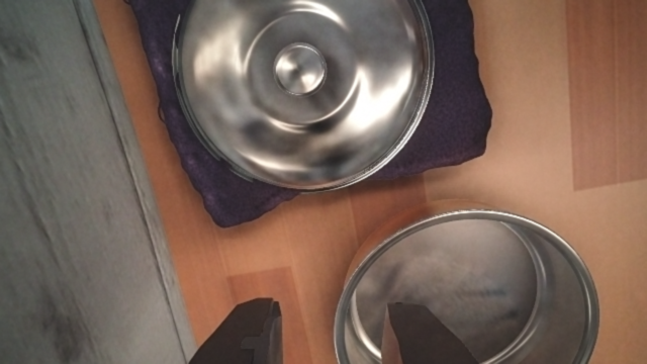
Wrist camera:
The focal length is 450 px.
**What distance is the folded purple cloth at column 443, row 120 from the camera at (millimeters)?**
163 mm.

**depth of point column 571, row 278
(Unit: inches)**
6.6 in.

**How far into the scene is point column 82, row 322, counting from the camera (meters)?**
0.123 m.

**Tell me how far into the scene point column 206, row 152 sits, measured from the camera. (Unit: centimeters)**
16.6 cm.

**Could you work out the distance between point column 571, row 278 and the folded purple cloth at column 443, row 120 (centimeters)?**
7.6 cm.

